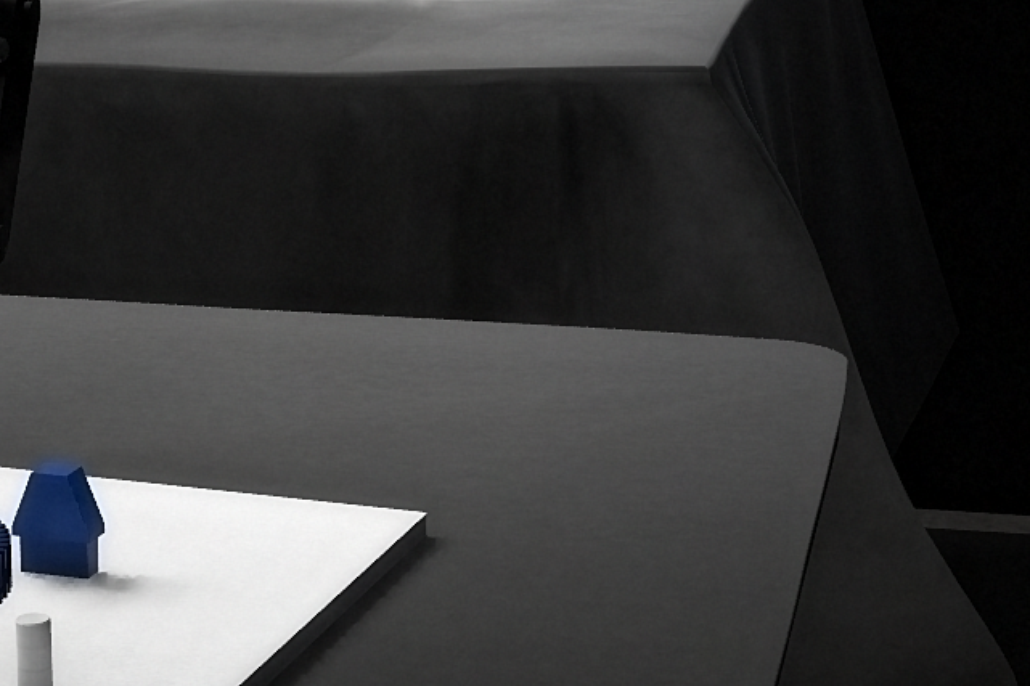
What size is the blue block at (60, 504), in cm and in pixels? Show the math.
True size ≈ 2.8 cm
Edges: (52, 575), (65, 464)
Size in the image = sqrt((65 - 52)^2 + (575 - 464)^2) = 112 px
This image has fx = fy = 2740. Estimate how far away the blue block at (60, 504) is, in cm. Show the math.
Distance from the camera = focal length * true size / size in the image = 2740 * 2.8 / 112 = 68.5 cm
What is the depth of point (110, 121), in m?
1.755
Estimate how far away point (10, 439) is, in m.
0.811
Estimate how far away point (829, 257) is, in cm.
245.3
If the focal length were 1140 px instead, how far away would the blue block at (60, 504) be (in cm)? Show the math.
Distance from the camera = focal length * true size / size in the image = 1140 * 2.8 / 112 = 28.5 cm
